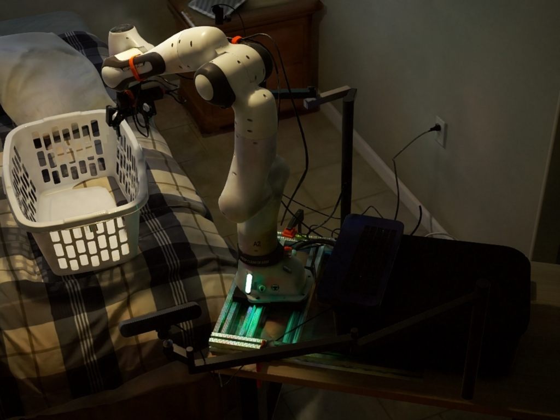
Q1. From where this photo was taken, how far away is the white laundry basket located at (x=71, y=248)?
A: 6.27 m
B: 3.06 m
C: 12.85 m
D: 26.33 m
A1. B

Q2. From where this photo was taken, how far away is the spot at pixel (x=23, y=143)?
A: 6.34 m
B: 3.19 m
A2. B

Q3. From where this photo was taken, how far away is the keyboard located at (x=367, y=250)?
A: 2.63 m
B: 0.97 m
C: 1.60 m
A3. A

